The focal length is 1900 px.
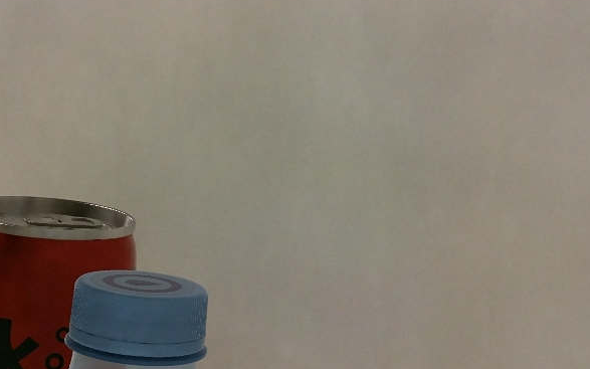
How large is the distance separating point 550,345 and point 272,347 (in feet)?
0.604

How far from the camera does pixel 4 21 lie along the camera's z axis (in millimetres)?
1038

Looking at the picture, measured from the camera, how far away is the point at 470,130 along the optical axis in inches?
25.57

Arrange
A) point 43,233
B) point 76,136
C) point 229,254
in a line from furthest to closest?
point 76,136, point 229,254, point 43,233

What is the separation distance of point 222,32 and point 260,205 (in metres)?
0.082

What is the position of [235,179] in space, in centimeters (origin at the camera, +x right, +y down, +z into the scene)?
(-2.5, -0.2, 79.9)

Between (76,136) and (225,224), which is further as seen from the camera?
(76,136)

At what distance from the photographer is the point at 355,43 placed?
0.717m

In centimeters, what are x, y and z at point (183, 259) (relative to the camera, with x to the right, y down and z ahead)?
(-4.9, 3.3, 84.1)

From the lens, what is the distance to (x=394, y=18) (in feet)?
2.274

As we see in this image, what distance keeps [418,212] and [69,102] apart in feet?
1.065

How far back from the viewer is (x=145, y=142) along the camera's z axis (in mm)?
878

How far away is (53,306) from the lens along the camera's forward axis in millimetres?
564

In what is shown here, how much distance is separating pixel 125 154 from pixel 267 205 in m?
0.143

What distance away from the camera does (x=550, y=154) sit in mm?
611

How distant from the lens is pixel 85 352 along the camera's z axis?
1.399 feet

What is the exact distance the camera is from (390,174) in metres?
0.694

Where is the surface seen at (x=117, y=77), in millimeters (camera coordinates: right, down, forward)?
(-85, -51, 907)

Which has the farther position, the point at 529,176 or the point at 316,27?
the point at 316,27

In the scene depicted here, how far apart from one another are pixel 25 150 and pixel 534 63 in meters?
0.447

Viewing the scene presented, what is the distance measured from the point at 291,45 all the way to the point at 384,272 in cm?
11.3

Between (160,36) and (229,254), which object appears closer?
(229,254)

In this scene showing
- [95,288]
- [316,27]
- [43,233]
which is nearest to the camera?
[95,288]
